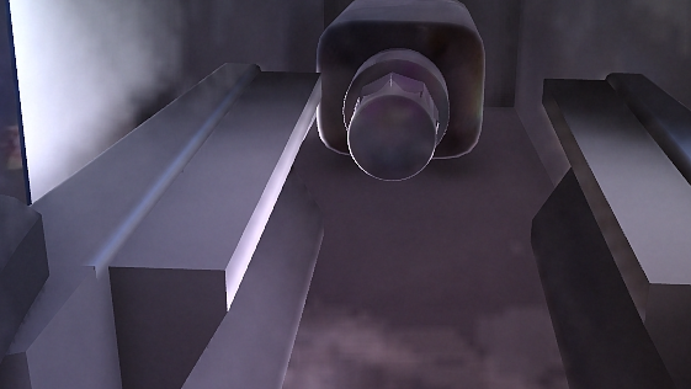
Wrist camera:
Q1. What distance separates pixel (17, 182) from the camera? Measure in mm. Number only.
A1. 1351

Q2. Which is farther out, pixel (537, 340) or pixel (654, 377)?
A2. pixel (537, 340)

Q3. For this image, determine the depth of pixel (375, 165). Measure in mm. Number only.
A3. 172

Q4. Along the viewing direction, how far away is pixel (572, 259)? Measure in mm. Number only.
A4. 91

